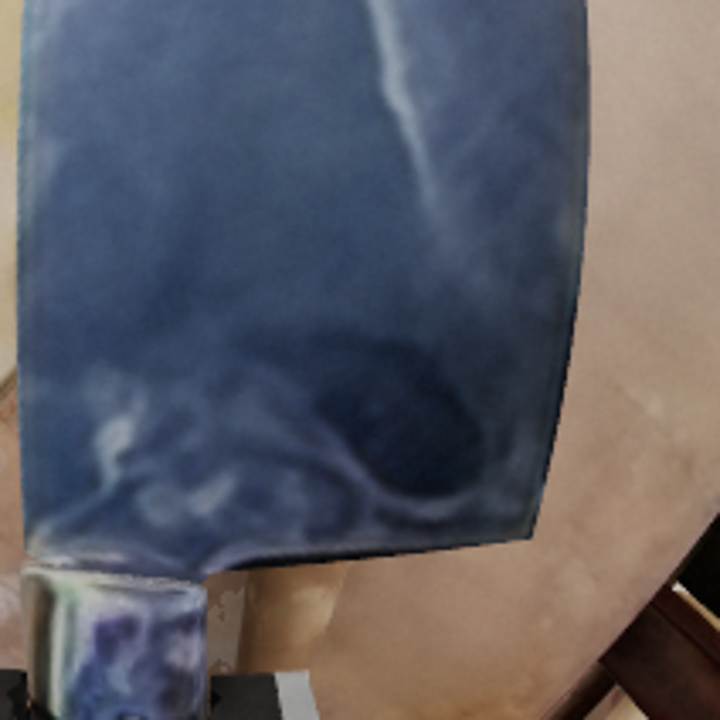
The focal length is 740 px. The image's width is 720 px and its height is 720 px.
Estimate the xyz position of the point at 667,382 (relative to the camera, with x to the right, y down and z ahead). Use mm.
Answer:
(95, 6, 214)

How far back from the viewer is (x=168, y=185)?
87 millimetres

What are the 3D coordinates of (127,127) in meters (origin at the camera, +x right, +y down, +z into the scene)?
(-0.027, -0.029, 0.084)

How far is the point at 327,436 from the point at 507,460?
0.090 ft

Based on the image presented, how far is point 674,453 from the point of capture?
0.725ft

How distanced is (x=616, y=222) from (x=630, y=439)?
0.210ft

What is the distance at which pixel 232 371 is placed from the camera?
93mm

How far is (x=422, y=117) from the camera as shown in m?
0.093

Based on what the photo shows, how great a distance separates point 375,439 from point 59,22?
0.068m

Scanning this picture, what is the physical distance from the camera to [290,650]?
0.573ft

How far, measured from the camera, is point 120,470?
9.2cm

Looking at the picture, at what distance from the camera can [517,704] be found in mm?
231

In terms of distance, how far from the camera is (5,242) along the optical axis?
0.158 metres

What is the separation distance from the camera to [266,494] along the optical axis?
98 millimetres

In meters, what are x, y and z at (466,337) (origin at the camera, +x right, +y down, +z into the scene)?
(0.015, -0.003, 0.100)
